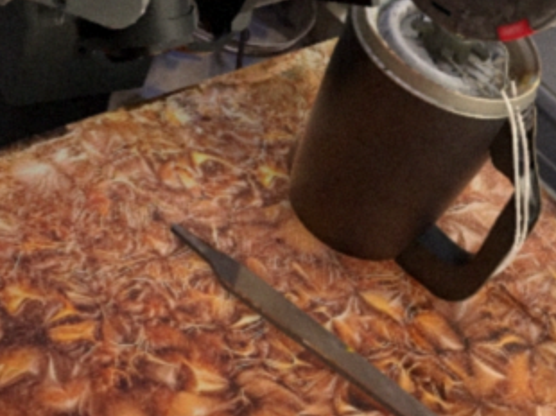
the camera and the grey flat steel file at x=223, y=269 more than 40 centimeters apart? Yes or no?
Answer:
yes
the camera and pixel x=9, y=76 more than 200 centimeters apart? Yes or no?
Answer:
no
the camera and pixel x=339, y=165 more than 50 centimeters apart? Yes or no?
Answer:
yes
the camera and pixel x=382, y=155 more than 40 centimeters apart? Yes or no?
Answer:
yes
